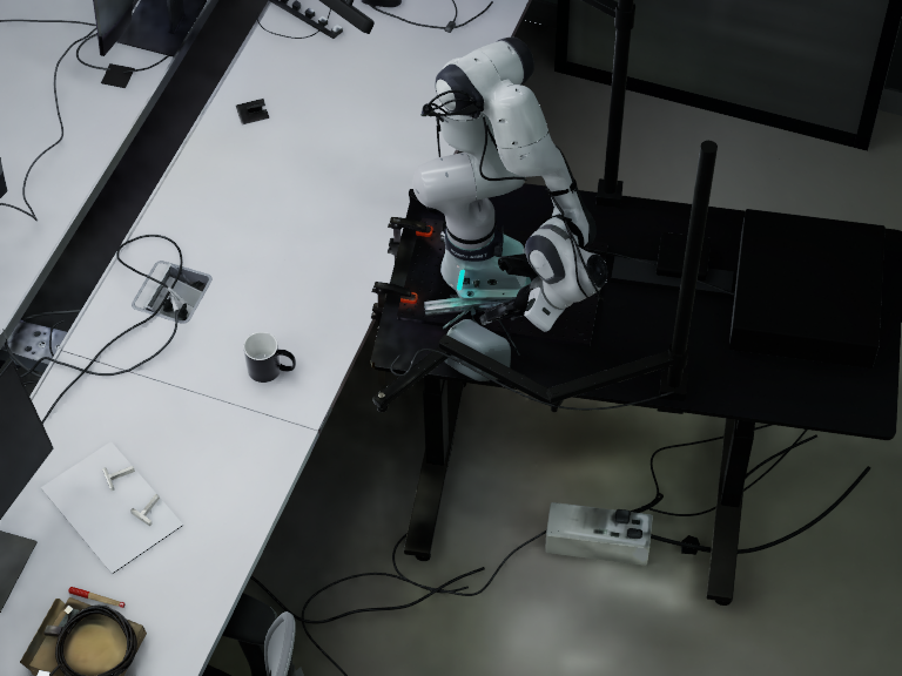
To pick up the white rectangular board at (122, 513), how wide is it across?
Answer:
0.20 meters.
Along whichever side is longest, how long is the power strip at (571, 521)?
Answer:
0.27 meters.
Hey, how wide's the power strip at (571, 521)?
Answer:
0.14 meters.
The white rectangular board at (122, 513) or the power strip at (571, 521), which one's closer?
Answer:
The white rectangular board.
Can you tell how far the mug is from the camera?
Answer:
4.49 meters.
